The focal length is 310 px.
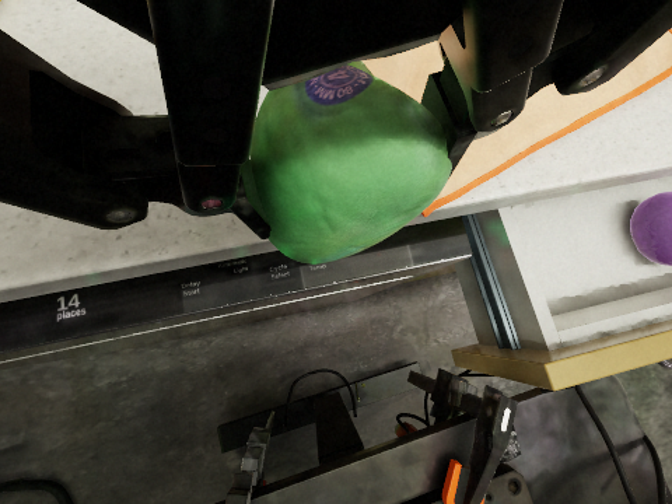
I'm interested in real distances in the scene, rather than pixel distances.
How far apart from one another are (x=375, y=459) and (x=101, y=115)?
0.325m

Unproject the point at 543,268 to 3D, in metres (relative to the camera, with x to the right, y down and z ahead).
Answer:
(0.251, 0.019, 0.374)

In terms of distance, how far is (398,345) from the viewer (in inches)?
40.84

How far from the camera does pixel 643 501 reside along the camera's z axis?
11.77 inches

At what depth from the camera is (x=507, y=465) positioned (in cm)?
29.1

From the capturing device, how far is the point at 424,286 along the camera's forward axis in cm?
109.6

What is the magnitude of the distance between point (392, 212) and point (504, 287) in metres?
0.246

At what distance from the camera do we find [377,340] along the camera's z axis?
3.393 ft

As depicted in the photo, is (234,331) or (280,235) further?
(234,331)

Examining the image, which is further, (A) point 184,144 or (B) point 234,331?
(B) point 234,331

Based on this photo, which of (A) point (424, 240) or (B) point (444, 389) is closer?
(A) point (424, 240)

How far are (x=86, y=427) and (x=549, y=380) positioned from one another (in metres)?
1.187

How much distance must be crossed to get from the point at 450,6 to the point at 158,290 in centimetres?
25.2

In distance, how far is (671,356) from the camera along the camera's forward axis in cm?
23.2

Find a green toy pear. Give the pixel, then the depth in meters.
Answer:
[366, 143], 0.081 meters

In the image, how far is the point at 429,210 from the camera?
19.8cm

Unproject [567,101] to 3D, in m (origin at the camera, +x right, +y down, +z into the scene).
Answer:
(0.171, -0.111, 0.229)

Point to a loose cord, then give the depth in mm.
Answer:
[606, 441], 270 mm

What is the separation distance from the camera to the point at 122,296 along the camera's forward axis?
0.232 metres
